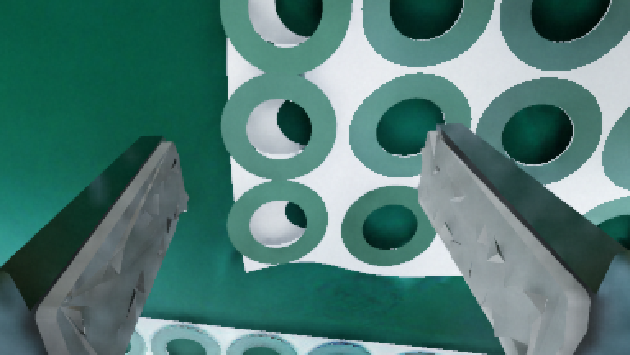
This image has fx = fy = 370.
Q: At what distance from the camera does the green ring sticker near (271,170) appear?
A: 0.110 m
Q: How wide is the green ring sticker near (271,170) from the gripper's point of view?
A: 0.032 m
